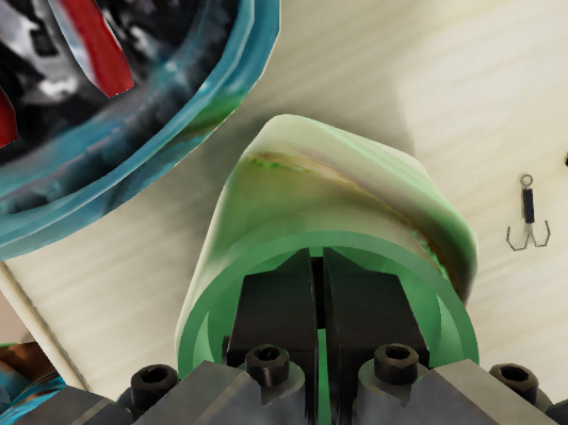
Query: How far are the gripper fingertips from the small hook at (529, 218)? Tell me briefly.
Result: The small hook at (529, 218) is 9.3 cm away.
